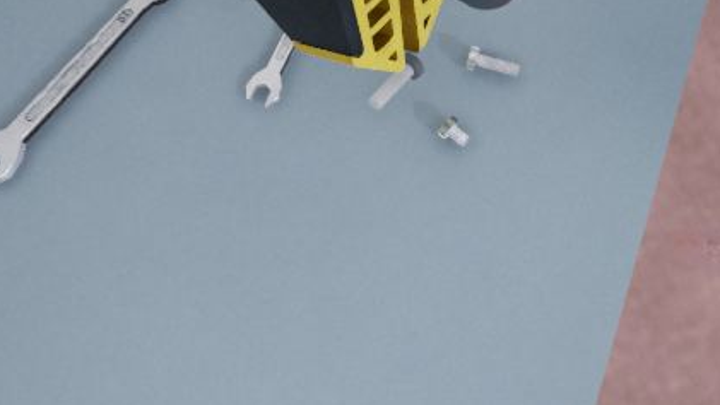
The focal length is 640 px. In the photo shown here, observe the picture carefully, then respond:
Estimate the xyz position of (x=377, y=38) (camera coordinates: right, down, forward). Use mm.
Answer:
(7, -60, 237)

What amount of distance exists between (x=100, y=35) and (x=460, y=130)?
0.178 m

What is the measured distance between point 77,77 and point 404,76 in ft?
0.523

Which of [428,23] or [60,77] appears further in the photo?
[60,77]

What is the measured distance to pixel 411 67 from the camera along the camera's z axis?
0.832 ft

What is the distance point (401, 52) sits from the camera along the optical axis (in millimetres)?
242

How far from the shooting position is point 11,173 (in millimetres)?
297

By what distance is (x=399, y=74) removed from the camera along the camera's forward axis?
0.252 metres

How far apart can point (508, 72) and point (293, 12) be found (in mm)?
127

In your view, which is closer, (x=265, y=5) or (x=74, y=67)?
(x=265, y=5)

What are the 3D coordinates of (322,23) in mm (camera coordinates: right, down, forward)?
(-12, -59, 215)

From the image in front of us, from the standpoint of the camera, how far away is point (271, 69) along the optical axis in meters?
0.313

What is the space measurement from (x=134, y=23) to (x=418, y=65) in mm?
153

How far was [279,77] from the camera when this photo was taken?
31.1cm

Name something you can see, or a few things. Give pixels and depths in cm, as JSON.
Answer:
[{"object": "bolt", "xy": [416, 72], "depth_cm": 25.4}, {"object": "silver wrench", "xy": [100, 46], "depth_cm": 31.7}]

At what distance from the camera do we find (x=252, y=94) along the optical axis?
310 mm

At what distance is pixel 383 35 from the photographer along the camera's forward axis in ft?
0.774
